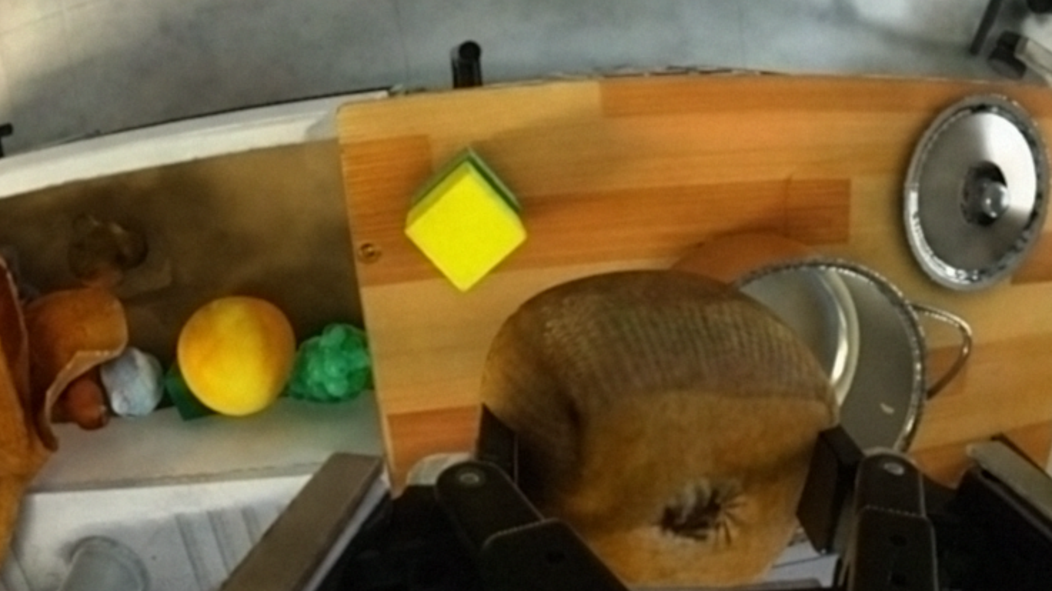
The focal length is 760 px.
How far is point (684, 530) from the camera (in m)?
0.14
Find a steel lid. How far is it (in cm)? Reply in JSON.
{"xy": [987, 233], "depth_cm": 32.6}
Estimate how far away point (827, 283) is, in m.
0.33
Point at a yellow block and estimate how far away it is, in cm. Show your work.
Location: (464, 200)
Opposite edges: (430, 258), (498, 197)
Apparent size = √((498 - 430)² + (258 - 197)²) = 91 px
True size ≈ 3.1 cm
Depth = focal length × true size / apparent size = 760 × 3.1 / 91 = 25.9 cm
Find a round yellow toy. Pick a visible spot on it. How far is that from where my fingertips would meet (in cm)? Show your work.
Where the fingertips would meet: pixel (647, 409), depth ≈ 17.1 cm
Round yellow toy: pixel (236, 343), depth ≈ 35.4 cm
Ahead = object depth - fingertip depth = 35.4 - 17.1 = 18.3 cm
Right of the fingertips ≈ -16.6 cm
Down from the fingertips ≈ -1.8 cm
Distance = √(ahead² + right² + down²) = √(18.3² + (-16.6)² + (-1.8)²) = 24.8 cm
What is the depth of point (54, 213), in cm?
36.6
